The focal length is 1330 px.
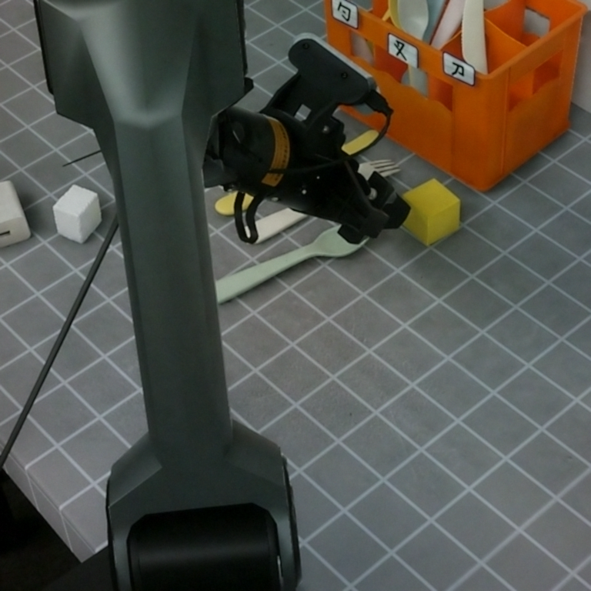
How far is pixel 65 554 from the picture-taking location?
1.792 metres

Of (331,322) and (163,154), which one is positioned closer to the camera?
(163,154)

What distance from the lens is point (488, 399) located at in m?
1.008

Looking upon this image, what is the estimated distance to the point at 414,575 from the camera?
90.7 cm

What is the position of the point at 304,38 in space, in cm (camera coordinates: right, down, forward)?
(0.7, -18.9, 98.0)

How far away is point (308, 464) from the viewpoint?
976 millimetres

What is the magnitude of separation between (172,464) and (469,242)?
524 millimetres

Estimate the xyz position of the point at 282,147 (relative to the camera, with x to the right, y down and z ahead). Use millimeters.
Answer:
(-9, -103, 929)

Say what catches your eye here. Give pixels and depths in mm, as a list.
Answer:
- green spoon [335,243]: 1125 mm
- white cube [76,222]: 1130 mm

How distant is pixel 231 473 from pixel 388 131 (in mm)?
609

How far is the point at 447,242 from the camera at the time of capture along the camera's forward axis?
1125mm

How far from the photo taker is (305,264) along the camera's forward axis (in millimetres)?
1116

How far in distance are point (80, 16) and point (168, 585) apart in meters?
0.285

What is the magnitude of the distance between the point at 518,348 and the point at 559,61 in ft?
0.952

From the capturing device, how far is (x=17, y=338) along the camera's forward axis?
1.078m

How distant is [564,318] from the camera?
105.8cm

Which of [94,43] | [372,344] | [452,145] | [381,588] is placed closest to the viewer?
[94,43]

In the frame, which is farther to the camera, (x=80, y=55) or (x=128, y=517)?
(x=128, y=517)
